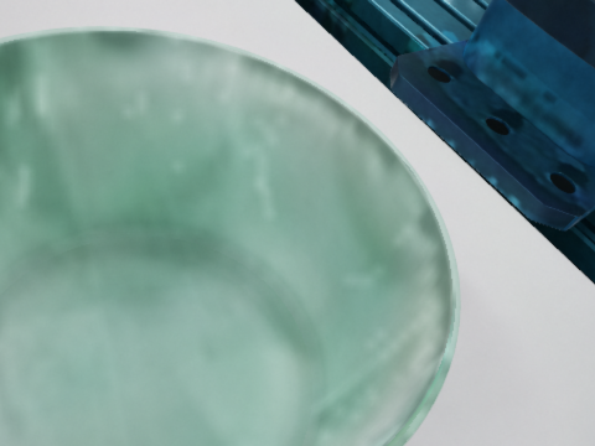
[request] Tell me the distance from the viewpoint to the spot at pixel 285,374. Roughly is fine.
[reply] 18 centimeters.
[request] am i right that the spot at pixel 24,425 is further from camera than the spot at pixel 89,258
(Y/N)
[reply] N.
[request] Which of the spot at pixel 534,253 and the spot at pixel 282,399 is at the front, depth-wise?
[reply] The spot at pixel 282,399.
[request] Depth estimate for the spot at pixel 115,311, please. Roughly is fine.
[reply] 18 centimeters.
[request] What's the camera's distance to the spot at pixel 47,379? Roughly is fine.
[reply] 16 centimeters.
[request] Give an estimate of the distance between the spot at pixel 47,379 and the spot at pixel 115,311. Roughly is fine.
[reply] 3 centimeters.
